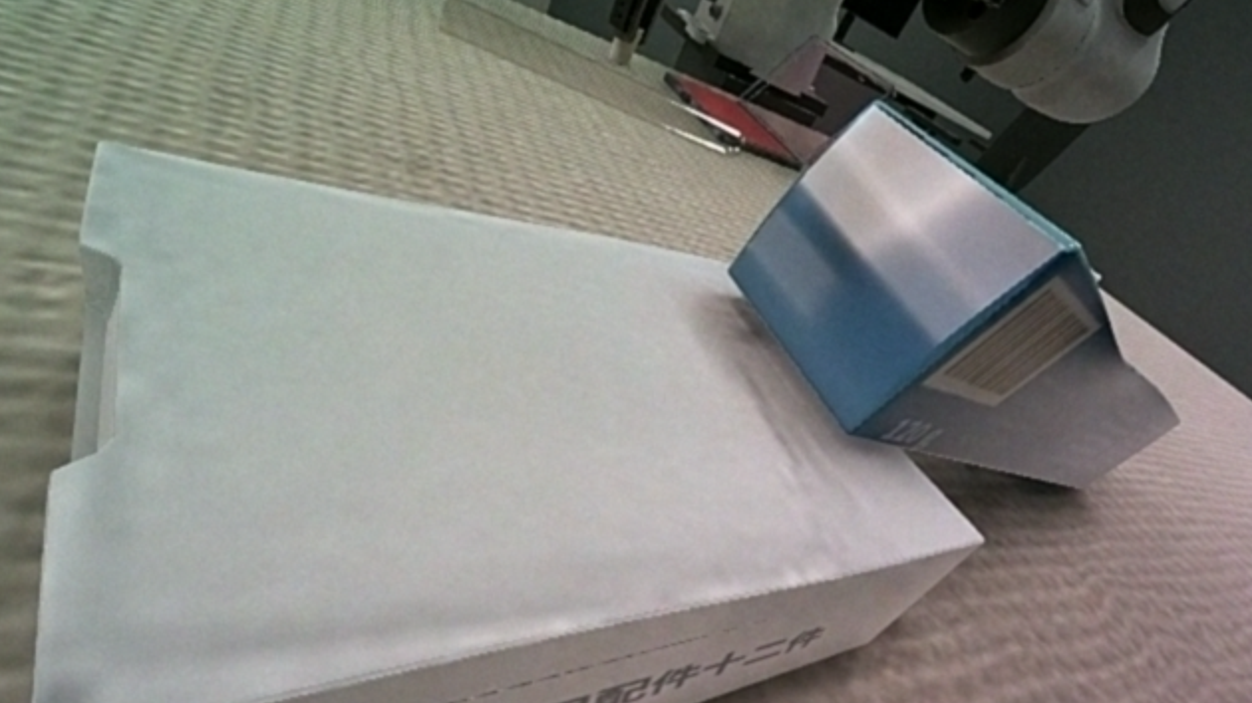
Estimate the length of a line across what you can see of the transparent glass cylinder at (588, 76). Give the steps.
Actual size ≈ 19.0 cm
Opposite edges: (441, 10), (744, 148)
Size in the image = √((744 - 441)² + (148 - 10)²) = 333 px
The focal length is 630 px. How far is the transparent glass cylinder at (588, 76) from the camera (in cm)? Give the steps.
Distance = focal length × actual size / size in the image = 630 × 19.0 / 333 = 35.9 cm
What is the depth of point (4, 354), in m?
0.107
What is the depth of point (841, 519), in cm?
10.4
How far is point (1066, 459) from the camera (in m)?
0.208
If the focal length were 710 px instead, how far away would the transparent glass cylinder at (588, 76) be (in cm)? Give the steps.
Distance = focal length × actual size / size in the image = 710 × 19.0 / 333 = 40.5 cm
